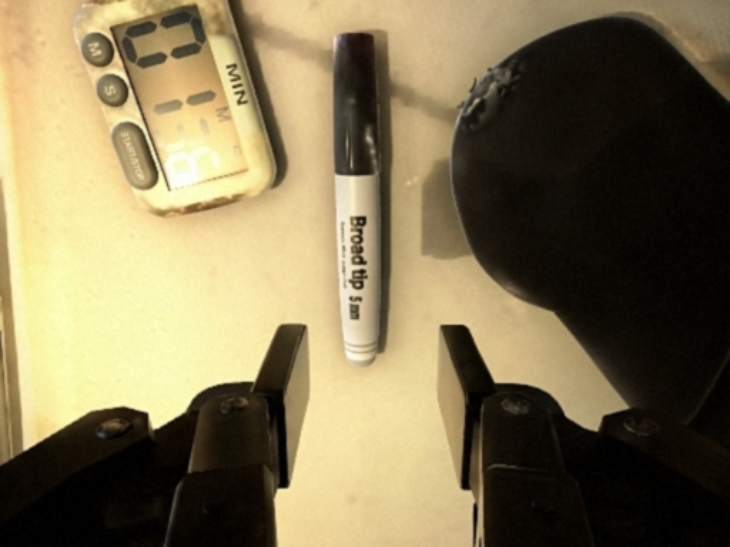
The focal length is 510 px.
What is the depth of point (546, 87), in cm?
17.1
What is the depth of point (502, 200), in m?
0.18
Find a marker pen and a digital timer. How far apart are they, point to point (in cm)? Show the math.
Marker pen: pixel (364, 144), depth: about 19.9 cm
Digital timer: pixel (157, 53), depth: about 19.4 cm
Gap across the image: about 8.5 cm
Depth gap = 19.9 - 19.4 = 0.5 cm
Straight-line distance = sqrt(gap across the image^2 + depth gap^2) = sqrt(8.5^2 + 0.5^2) = 8.5 cm
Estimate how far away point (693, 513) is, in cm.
7.9
